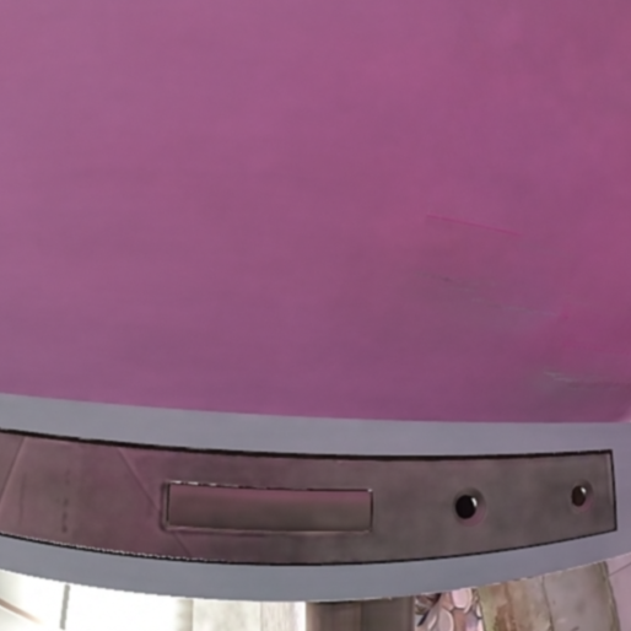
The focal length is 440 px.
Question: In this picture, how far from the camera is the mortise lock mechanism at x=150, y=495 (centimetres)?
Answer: ~7.5 centimetres.

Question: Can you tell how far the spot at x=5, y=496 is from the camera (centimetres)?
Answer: ~6.8 centimetres.

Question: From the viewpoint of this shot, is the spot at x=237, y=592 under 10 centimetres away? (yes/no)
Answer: Yes.

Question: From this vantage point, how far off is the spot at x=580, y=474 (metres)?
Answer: ~0.092 metres.

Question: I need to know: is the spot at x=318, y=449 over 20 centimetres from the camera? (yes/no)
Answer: No.

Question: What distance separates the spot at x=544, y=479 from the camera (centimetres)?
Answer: ~9.0 centimetres.

